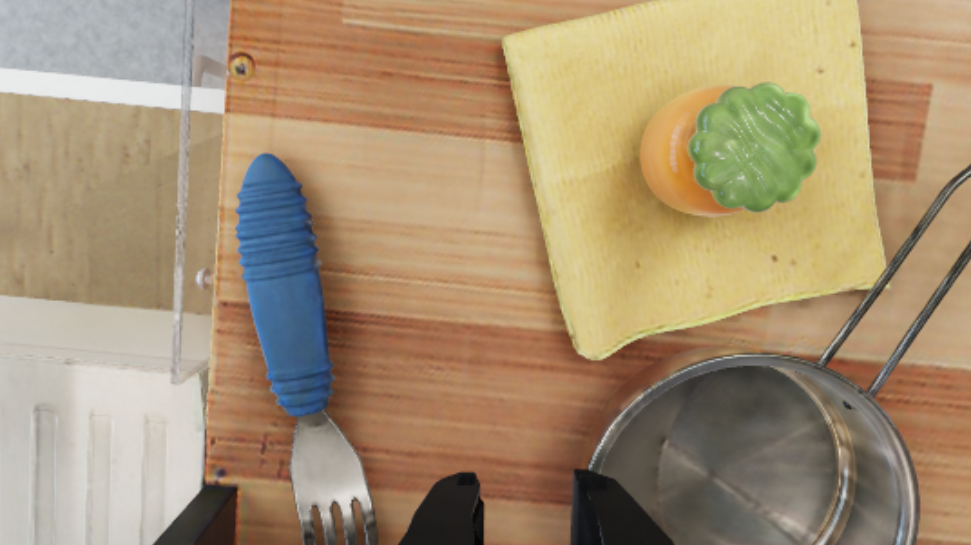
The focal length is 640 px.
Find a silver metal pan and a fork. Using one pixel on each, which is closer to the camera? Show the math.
Silver metal pan: pixel (834, 497), depth: about 21.8 cm
Fork: pixel (299, 344), depth: about 19.8 cm
Compare the depths: 19.8 < 21.8
Closer to the camera: fork
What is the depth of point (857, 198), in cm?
20.2
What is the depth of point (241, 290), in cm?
21.1
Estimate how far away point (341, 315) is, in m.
0.212
